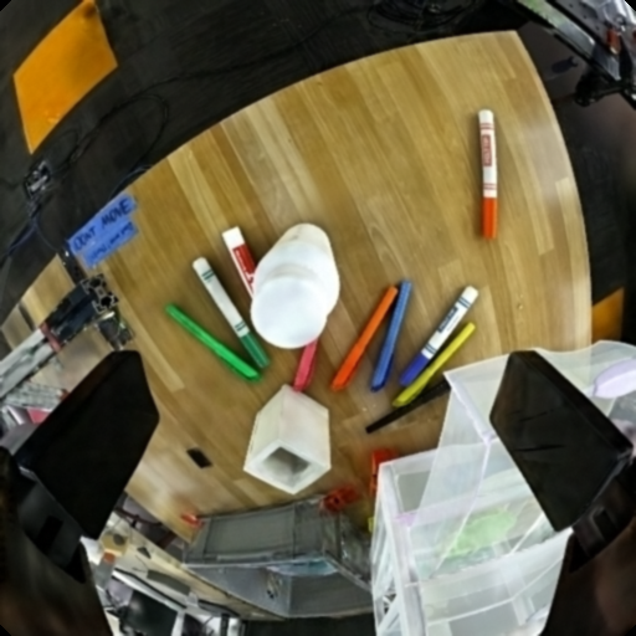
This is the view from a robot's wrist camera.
depth to the red marker at pixel column 241, row 262 (cm): 28
Euclidean the white marker at pixel column 232, row 319–the white bottle at pixel column 301, row 250 (cm): 18
the white bottle at pixel column 301, row 250 z distance from camera (cm): 16
